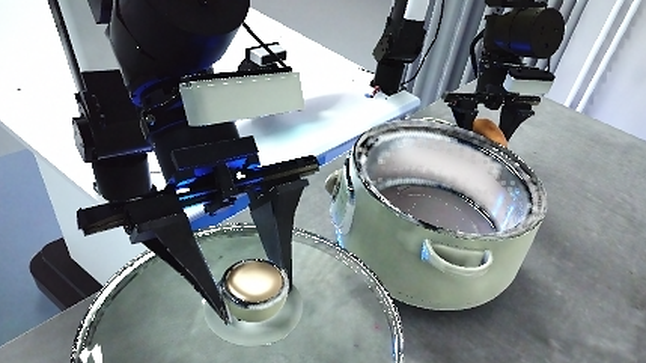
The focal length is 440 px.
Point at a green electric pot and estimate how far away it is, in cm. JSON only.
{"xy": [434, 178], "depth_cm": 65.0}
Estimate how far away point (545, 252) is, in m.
0.671
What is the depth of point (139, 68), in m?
0.273
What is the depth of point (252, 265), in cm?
31.4
